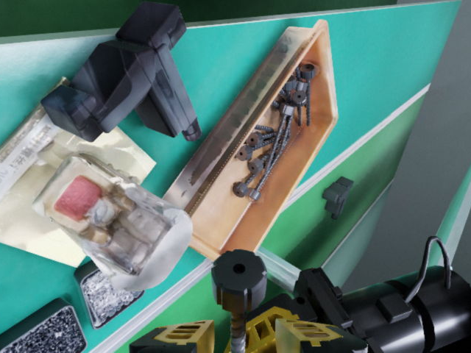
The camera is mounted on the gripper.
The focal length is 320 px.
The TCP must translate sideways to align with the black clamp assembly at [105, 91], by 4.4 inches left.
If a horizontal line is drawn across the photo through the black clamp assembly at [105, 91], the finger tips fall below it.
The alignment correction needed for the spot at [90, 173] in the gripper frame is 4.7 inches left and 3.3 inches up.
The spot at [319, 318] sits 2.9 inches from the gripper's fingertips.
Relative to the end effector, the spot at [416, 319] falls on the right.
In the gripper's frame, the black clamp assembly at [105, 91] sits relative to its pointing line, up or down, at 5.9 inches up.
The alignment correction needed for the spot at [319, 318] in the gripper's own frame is 2.1 inches right and 0.7 inches down.
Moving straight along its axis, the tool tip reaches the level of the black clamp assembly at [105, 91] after 3.6 inches.
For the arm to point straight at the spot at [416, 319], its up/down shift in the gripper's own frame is 0.7 inches down.
